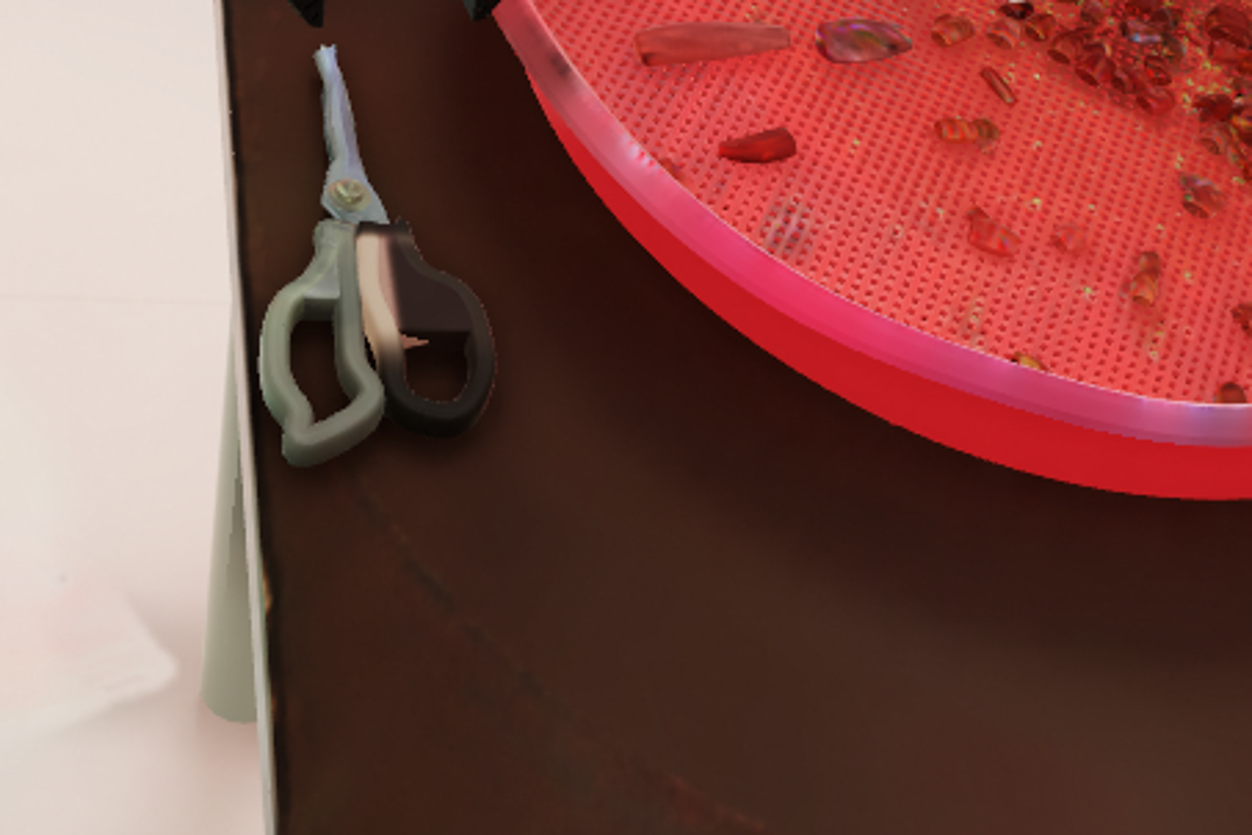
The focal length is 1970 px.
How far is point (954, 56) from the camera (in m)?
0.870
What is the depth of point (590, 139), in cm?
70.2
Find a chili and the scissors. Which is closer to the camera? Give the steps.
Chili: pixel (847, 40), depth ≈ 83.7 cm
Scissors: pixel (366, 291), depth ≈ 70.3 cm
Compare the depths: 70.3 < 83.7
Answer: scissors
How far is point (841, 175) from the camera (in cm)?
80.9
